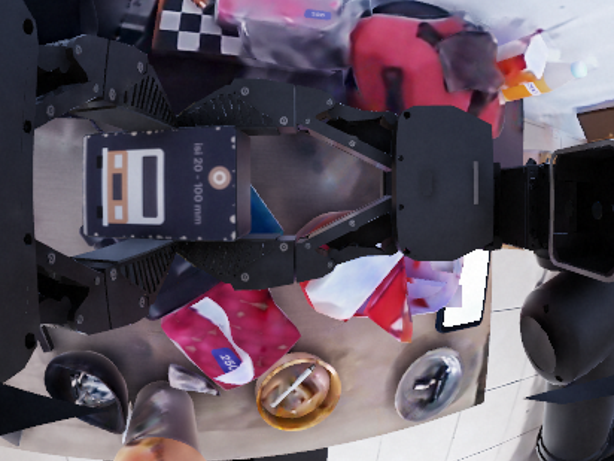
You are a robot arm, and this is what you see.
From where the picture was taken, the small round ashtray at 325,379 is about 419mm away.
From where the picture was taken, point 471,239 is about 183mm away.
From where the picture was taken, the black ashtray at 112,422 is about 316mm away.
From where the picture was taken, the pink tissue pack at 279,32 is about 519mm away.
